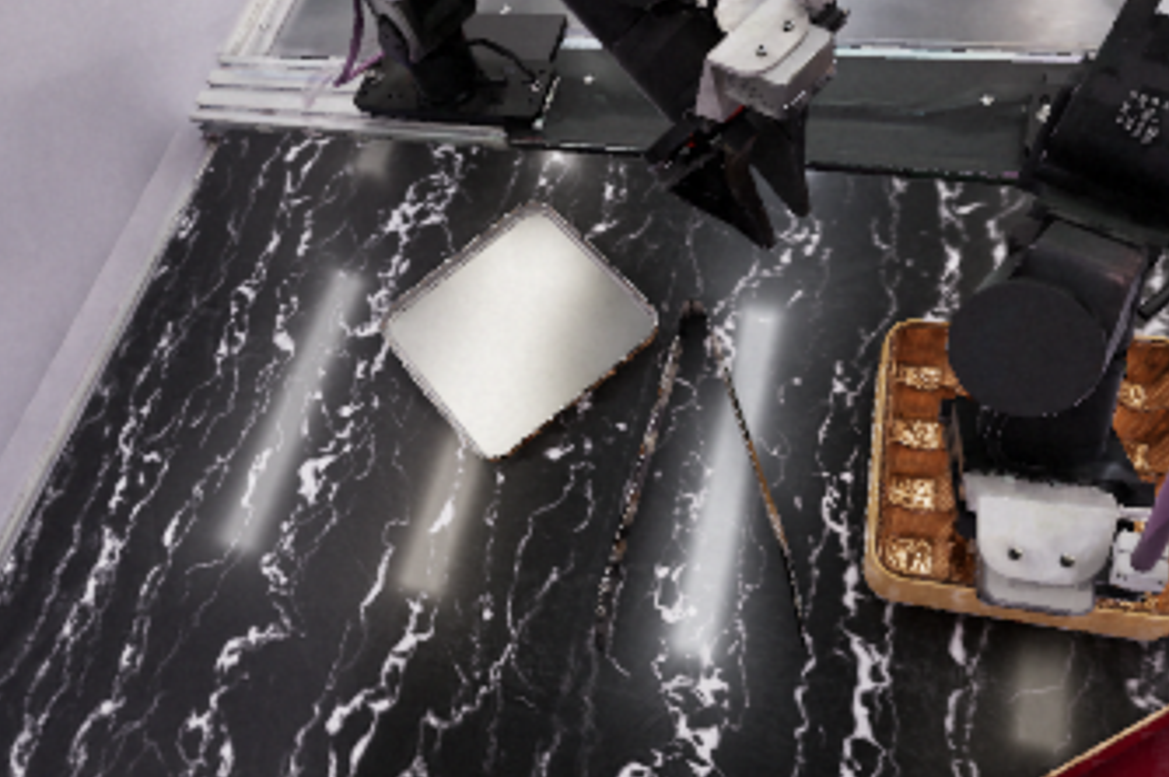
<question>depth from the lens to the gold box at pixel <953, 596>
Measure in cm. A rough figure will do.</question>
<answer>54 cm.</answer>
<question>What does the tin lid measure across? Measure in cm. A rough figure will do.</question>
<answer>19 cm.</answer>
